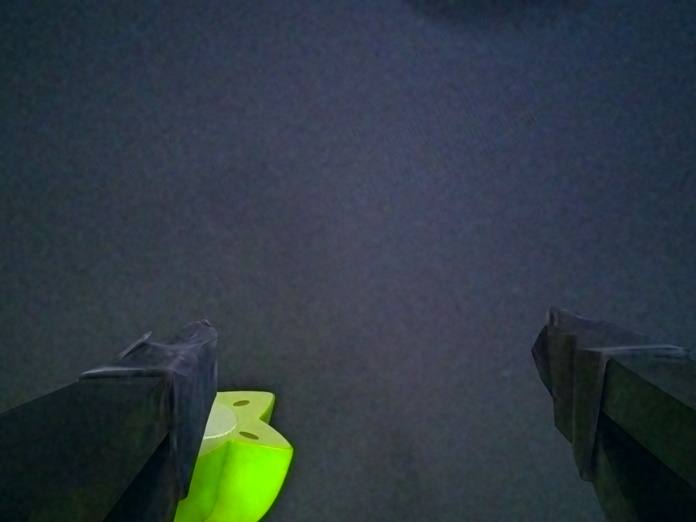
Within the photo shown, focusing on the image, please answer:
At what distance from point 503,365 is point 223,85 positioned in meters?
0.11

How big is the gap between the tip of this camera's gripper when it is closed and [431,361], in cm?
8.5

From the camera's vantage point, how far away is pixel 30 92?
0.776 feet

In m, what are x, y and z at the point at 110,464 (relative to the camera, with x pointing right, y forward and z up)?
(-0.028, 0.096, -0.024)

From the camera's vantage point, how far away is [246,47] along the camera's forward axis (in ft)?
0.77

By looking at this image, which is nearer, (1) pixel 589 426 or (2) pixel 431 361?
(1) pixel 589 426

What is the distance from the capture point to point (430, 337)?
0.23 m

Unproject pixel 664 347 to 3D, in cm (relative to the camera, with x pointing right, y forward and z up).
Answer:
(4.6, 11.9, -1.3)

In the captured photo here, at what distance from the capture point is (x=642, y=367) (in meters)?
0.11

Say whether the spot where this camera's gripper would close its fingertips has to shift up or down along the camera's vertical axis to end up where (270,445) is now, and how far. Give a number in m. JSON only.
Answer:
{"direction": "down", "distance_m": 0.032}

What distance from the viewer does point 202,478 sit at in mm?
195

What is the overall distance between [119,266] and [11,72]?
65mm

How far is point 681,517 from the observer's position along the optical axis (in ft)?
0.38

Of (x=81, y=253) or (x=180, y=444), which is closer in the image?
(x=180, y=444)

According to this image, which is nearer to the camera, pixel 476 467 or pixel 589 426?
pixel 589 426

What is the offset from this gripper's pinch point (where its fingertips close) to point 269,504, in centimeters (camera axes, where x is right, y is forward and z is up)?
(-2.5, 5.6, -4.8)

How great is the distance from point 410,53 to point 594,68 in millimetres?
52

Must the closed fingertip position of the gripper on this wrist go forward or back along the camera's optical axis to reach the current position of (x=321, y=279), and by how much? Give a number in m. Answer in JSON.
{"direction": "forward", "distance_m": 0.083}

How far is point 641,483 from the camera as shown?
0.394ft

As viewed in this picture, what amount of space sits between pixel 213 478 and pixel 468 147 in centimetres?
11.4

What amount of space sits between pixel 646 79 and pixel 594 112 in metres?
0.02

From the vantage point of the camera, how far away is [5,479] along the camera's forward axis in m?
0.08

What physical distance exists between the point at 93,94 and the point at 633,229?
0.16 metres

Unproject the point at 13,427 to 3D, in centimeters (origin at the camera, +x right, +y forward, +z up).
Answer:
(-4.0, 9.6, -2.0)

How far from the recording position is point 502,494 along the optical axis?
23.1 centimetres
